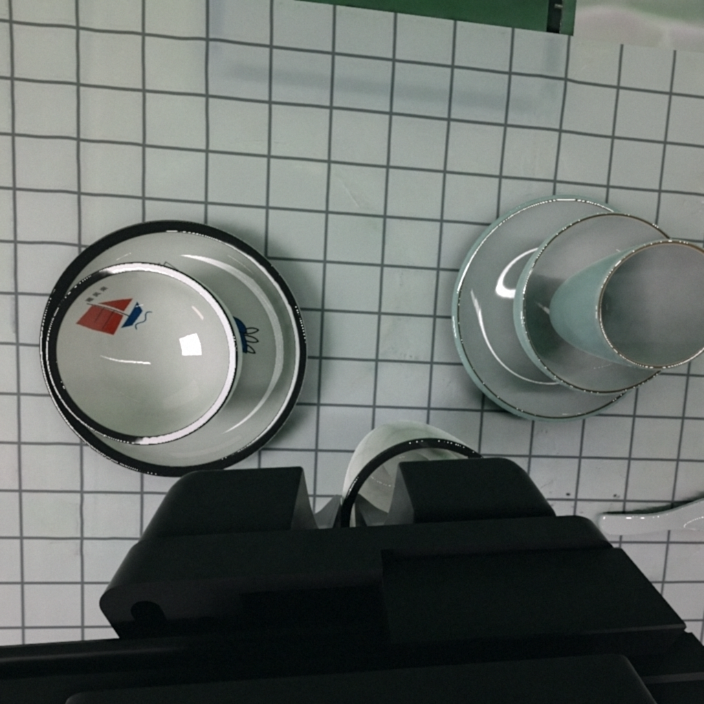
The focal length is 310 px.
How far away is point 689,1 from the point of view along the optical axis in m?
0.253

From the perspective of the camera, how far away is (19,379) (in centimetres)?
24.0

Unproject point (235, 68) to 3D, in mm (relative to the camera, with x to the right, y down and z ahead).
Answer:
(-89, -216, 233)

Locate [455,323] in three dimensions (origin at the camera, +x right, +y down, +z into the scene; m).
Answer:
(0.081, -0.022, 0.238)

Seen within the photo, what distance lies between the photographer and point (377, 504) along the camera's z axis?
18.6 cm

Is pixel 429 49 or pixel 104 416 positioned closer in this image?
pixel 104 416

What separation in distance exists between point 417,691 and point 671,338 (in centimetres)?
26.2

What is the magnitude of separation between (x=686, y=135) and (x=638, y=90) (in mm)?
58

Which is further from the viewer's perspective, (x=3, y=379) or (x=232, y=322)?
(x=3, y=379)

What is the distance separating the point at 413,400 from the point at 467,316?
3.24 inches

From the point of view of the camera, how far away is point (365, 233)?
0.249 m

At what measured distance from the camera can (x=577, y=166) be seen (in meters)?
0.256

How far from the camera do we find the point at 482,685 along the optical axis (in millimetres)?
25

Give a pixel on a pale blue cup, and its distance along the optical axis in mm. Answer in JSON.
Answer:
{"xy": [656, 332], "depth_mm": 204}

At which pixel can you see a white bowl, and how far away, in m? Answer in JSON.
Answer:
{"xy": [123, 344], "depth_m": 0.219}

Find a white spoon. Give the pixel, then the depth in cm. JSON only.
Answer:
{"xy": [633, 523], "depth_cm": 26.7}

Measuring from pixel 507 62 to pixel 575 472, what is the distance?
351 mm

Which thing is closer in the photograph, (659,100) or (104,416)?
(104,416)

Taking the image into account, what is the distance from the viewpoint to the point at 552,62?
24.7cm

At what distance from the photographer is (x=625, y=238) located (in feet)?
0.736
